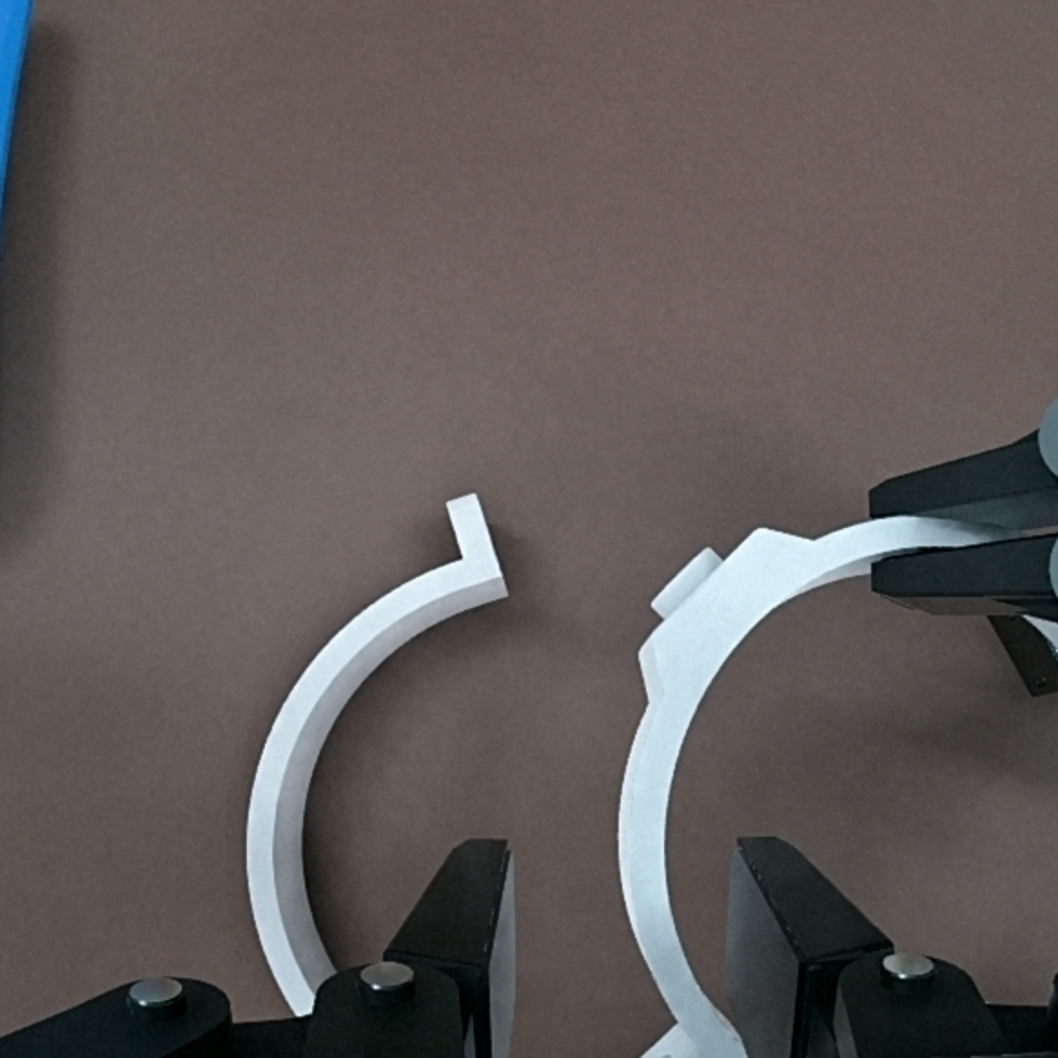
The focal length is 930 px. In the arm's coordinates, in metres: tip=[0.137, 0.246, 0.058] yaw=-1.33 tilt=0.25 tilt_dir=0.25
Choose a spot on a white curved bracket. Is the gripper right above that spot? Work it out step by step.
White curved bracket: pixel (714, 596)
Where the gripper would land: (594, 844)
Error right in the image ≈ 0.018 m
Error up in the image ≈ 0.050 m
Image right, in the arm's axes = (cos(yaw), sin(yaw)) = (cos(-1.33), sin(-1.33)) = (0.238, -0.971)
Image up, in the arm's axes = (-sin(yaw), cos(yaw)) = (0.971, 0.238)
Move = error right * image right + error up * image up = 0.018 * (0.238, -0.971) + 0.050 * (0.971, 0.238) = (0.053, -0.006) m
Goal = tip + move = (0.137, 0.246) + (0.053, -0.006) = (0.190, 0.240) m
Length of the move = sqrt(0.053^2 + (-0.006)^2) = 0.053 m
Lined up (within 0.02 m)? 0.053 >= 0.02, so no
